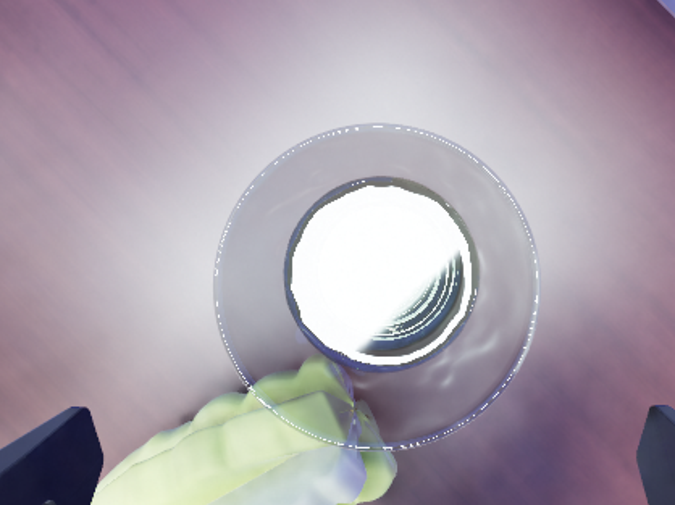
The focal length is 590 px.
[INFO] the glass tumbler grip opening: 81 mm
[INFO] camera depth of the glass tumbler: 196 mm
